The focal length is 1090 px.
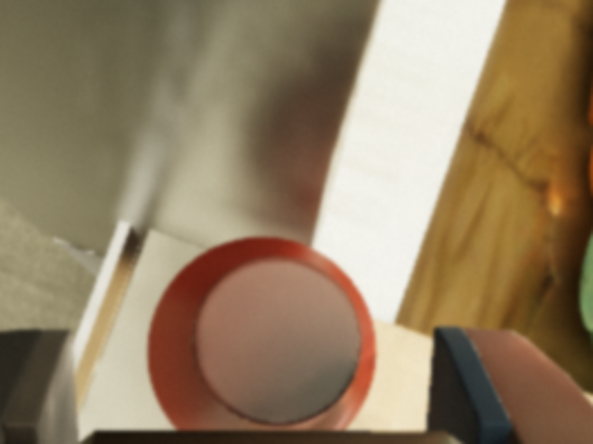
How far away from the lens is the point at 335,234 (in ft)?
1.243

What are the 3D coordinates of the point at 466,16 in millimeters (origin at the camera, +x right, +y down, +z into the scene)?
(60, -73, 393)

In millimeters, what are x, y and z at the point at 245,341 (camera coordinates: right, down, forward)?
(-6, 15, 133)

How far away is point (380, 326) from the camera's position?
1.234ft

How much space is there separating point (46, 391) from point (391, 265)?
0.262m

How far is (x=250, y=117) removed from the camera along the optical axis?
11.6 centimetres

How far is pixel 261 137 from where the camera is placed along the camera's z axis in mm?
124

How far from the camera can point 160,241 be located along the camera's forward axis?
0.239 metres

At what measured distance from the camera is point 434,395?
0.147 m

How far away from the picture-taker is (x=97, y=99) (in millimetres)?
133

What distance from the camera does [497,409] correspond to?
0.406ft

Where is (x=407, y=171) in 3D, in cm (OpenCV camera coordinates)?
(3.9, -1.8, 38.4)

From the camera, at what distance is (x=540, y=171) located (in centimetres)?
52.5
